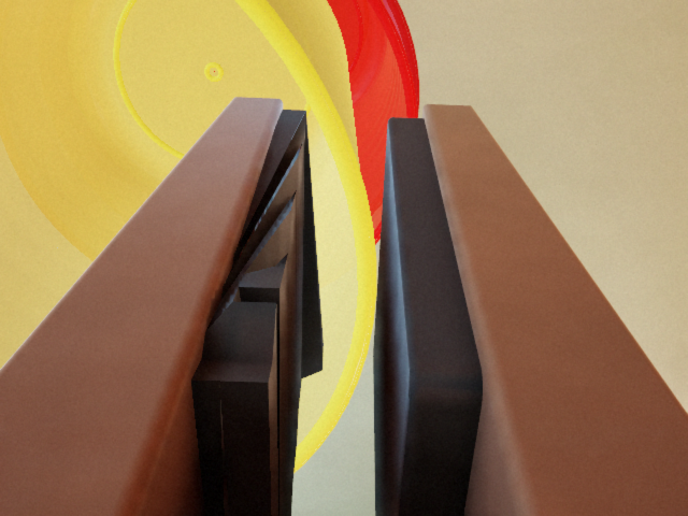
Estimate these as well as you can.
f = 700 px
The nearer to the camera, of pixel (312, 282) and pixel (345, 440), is pixel (312, 282).
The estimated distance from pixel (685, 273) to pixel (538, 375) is 23 cm.
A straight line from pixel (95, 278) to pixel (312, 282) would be 3 cm long.
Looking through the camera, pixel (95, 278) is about 3 cm away.
